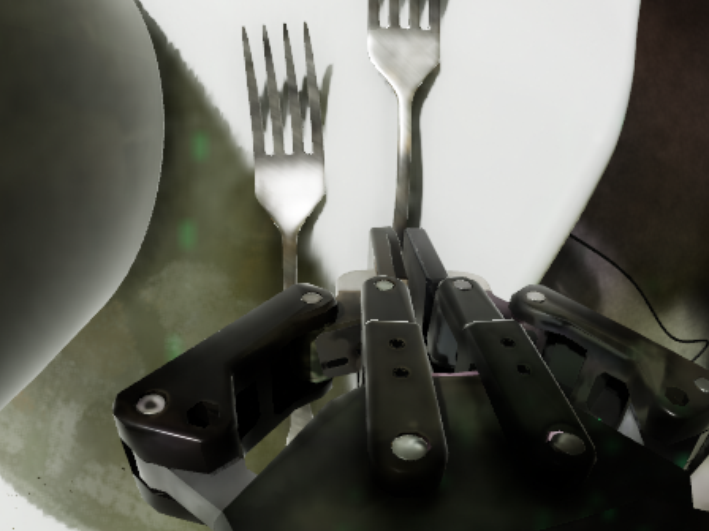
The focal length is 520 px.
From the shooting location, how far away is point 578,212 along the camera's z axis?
0.178m

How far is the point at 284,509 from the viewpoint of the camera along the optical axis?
7.0 centimetres

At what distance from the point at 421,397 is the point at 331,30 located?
0.410ft

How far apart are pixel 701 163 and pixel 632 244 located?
0.923 feet

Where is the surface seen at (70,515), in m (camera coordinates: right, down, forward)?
(-0.145, 0.132, 0.219)

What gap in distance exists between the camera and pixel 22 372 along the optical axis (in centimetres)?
10.1

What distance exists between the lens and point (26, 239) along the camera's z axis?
0.081m

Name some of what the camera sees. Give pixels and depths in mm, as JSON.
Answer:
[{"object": "silver fork", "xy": [409, 65], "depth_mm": 157}]

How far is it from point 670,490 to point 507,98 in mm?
132

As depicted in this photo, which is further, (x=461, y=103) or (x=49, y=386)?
(x=49, y=386)

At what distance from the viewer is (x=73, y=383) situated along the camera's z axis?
0.195 meters

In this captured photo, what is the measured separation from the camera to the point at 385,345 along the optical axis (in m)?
0.096

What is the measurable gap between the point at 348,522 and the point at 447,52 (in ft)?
0.473

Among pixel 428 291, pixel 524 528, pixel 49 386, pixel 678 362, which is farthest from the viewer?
pixel 49 386

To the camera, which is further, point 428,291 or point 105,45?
point 428,291

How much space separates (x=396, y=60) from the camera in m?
0.157

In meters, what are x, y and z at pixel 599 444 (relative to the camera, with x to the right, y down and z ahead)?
(0.044, 0.032, 0.083)

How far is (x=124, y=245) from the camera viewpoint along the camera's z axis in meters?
0.144
